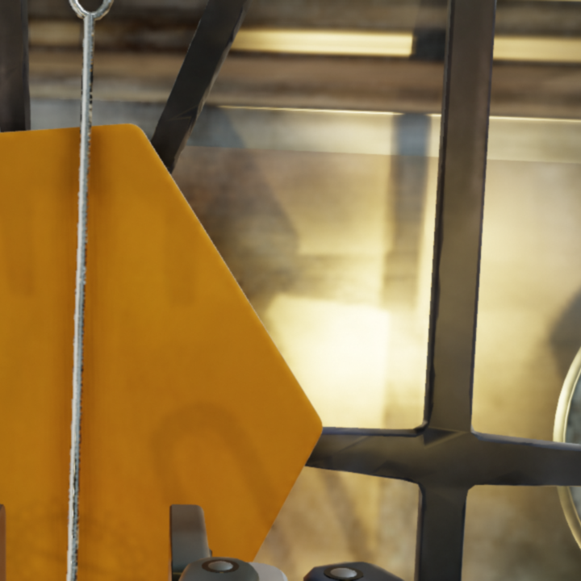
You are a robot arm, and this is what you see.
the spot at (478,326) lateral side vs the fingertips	right
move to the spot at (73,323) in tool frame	left 0.9 centimeters, up 3.7 centimeters, forward 7.2 centimeters
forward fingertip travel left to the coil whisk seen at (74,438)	6.5 centimeters
